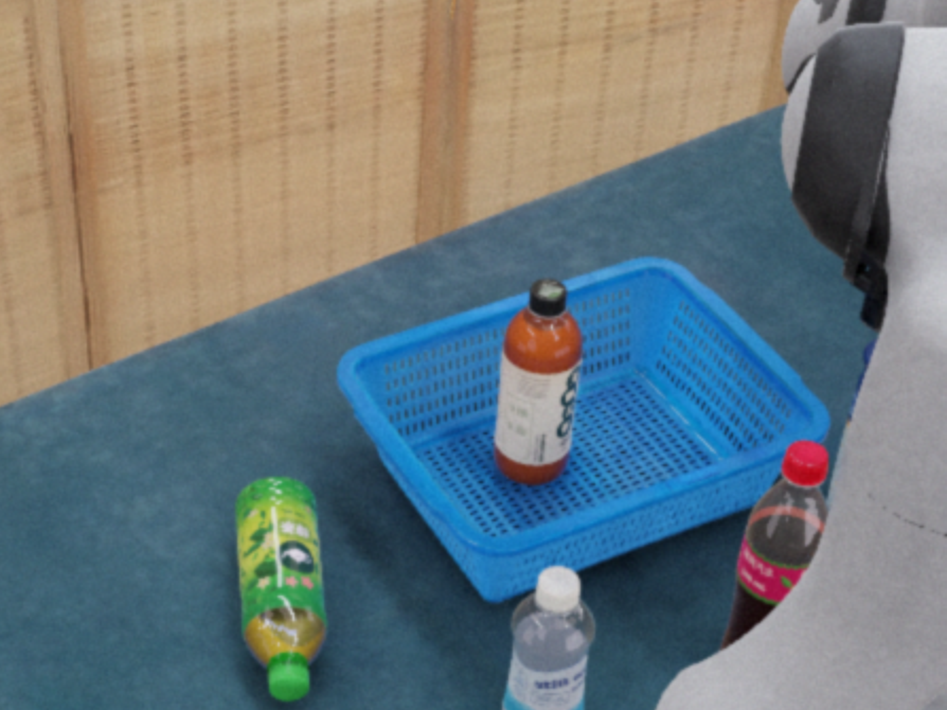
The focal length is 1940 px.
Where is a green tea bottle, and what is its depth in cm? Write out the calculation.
Position in the image: (289, 556)
Edge pixels: (239, 577), (321, 572)
Apparent span = √((321 - 239)² + (577 - 572)²) = 82 px
True span ≈ 6.5 cm
Distance from the camera = focal length × true span / apparent span = 1940 × 6.5 / 82 = 153.8 cm
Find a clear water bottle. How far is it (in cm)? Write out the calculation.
Position in the image: (541, 696)
Edge pixels: (510, 668), (584, 679)
Apparent span = √((584 - 510)² + (679 - 668)²) = 75 px
True span ≈ 5.4 cm
Distance from the camera = focal length × true span / apparent span = 1940 × 5.4 / 75 = 139.7 cm
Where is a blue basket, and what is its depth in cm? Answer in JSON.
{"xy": [467, 543], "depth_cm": 148.3}
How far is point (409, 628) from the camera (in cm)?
155.4
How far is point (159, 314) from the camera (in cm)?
258.4
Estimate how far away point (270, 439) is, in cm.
171.2
